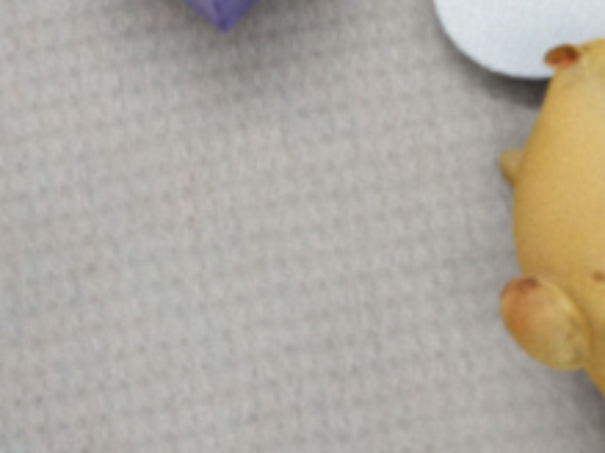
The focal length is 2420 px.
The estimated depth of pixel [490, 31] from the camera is 0.907 m.
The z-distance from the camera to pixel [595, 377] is 0.831 m.
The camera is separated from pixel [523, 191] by 0.828 m.
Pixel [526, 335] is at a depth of 0.794 m.
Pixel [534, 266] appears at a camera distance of 0.823 m.
